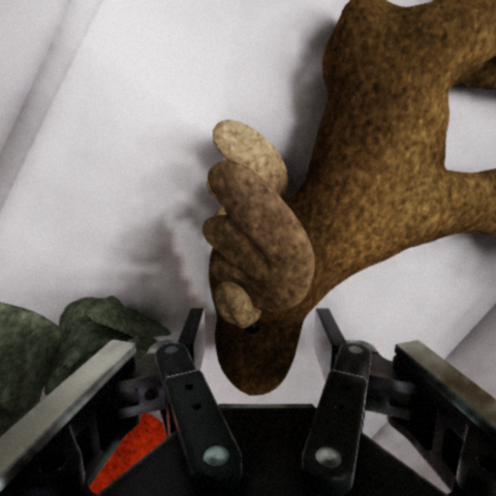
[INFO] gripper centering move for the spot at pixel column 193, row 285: Left 4 cm, up 1 cm.
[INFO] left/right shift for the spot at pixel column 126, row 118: Left 7 cm.
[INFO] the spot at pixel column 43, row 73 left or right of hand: Left.
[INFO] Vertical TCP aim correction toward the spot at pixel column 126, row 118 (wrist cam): Up.
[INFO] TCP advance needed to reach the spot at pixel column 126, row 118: 2 cm.
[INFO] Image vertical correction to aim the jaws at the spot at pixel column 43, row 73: Up.
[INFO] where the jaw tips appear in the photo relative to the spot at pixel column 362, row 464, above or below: Above.
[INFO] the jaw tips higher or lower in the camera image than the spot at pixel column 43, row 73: Lower.
